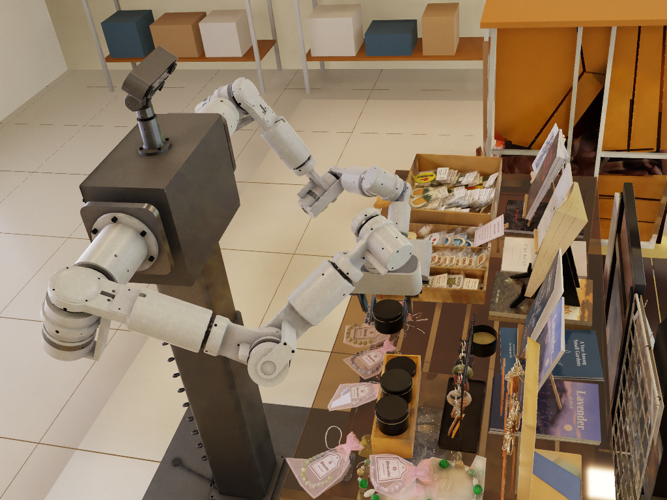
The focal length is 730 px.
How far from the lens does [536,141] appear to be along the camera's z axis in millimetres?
3069

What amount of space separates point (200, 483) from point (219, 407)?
1.364 feet

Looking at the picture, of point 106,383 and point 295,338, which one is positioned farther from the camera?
point 106,383

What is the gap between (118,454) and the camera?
8.519ft

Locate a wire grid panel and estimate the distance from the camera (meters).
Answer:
(641, 443), 1.380 meters

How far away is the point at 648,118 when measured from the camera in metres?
2.893

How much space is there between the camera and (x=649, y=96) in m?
2.839

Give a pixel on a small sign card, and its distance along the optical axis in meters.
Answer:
[497,224], 1.903 meters

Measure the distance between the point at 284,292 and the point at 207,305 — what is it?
161.8 centimetres

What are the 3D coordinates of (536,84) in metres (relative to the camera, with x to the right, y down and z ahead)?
(0.810, -0.660, 2.925)

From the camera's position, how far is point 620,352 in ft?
5.352

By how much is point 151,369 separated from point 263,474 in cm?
108.0

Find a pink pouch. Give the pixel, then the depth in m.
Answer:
(394, 474), 1.382 m

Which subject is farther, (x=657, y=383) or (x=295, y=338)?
(x=657, y=383)

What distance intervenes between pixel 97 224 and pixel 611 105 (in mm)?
2242

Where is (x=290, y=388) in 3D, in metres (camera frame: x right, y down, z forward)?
(-0.164, 0.523, 2.767)

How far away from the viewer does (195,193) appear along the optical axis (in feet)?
4.792

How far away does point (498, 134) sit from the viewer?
10.147ft

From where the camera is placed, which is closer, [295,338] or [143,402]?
[295,338]

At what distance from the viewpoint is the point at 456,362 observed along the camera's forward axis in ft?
4.983
